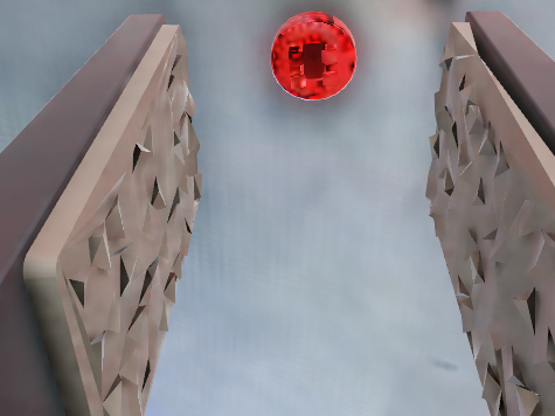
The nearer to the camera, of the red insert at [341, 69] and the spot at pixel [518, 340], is the spot at pixel [518, 340].
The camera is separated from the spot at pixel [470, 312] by 6.2 centimeters.
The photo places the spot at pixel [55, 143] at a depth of 4.8 centimeters.
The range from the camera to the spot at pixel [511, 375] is 4.8 centimeters.
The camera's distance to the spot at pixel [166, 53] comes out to 6.6 centimeters.
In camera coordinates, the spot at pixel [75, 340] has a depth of 4.0 centimeters.
